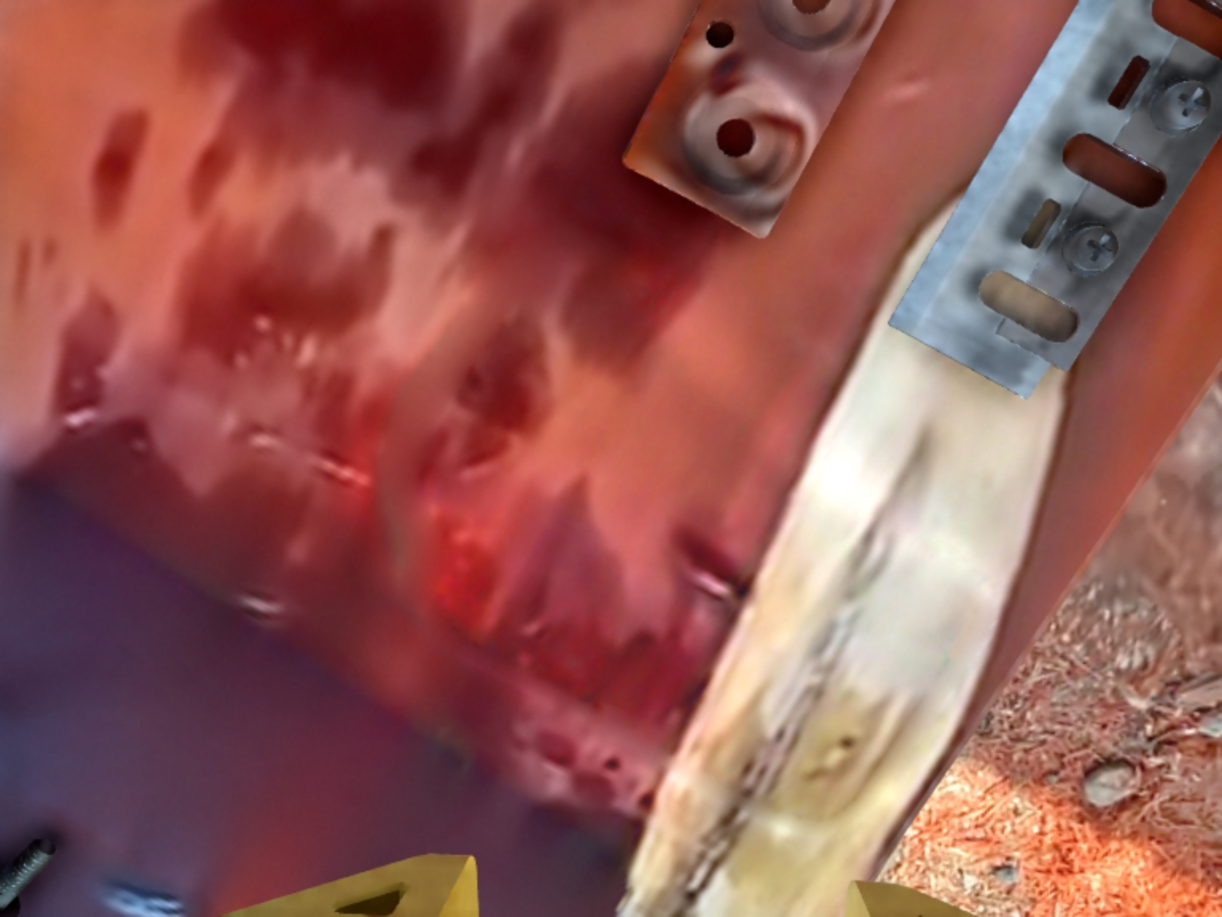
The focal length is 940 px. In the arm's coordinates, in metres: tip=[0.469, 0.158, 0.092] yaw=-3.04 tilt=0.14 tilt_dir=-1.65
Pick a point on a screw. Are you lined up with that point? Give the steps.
Screw: pixel (11, 877)
Where the gripper would land: (657, 562)
Offset right in the image: about -0.135 m
Offset up in the image: about -0.074 m
Image right, in the arm's axes = (cos(yaw), sin(yaw)) = (cos(-3.04), sin(-3.04)) = (-0.995, -0.101)
Image up, in the arm's axes = (-sin(yaw), cos(yaw)) = (0.101, -0.995)
Move = offset right * image right + offset up * image up = -0.135 * (-0.995, -0.101) + (-0.074) * (0.101, -0.995) = (0.127, 0.087) m
Target = tip + move = (0.469, 0.158) + (0.127, 0.087) = (0.596, 0.245) m
Length of the move = sqrt(0.127^2 + 0.087^2) = 0.154 m
Lined up (within 0.02 m)? 0.154 >= 0.02, so no
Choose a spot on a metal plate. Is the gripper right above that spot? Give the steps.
Metal plate: pixel (790, 97)
Where the gripper would land: (657, 562)
Offset right in the image: about 0.019 m
Offset up in the image: about 0.086 m
Image right, in the arm's axes = (cos(yaw), sin(yaw)) = (cos(-3.04), sin(-3.04)) = (-0.995, -0.101)
Image up, in the arm's axes = (-sin(yaw), cos(yaw)) = (0.101, -0.995)
Move = offset right * image right + offset up * image up = 0.019 * (-0.995, -0.101) + 0.086 * (0.101, -0.995) = (-0.010, -0.087) m
Target = tip + move = (0.469, 0.158) + (-0.010, -0.087) = (0.459, 0.071) m
Length of the move = sqrt((-0.010)^2 + (-0.087)^2) = 0.088 m
Lined up (within 0.02 m)? 0.088 >= 0.02, so no
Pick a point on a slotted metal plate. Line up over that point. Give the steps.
Slotted metal plate: pixel (1087, 220)
Where the gripper would land: (657, 562)
Offset right in the image: about 0.072 m
Offset up in the image: about 0.067 m
Image right, in the arm's axes = (cos(yaw), sin(yaw)) = (cos(-3.04), sin(-3.04)) = (-0.995, -0.101)
Image up, in the arm's axes = (-sin(yaw), cos(yaw)) = (0.101, -0.995)
Move = offset right * image right + offset up * image up = 0.072 * (-0.995, -0.101) + 0.067 * (0.101, -0.995) = (-0.065, -0.074) m
Target = tip + move = (0.469, 0.158) + (-0.065, -0.074) = (0.404, 0.084) m
Length of the move = sqrt((-0.065)^2 + (-0.074)^2) = 0.098 m
Lined up before the move (within 0.02 m)? 0.098 >= 0.02, so no
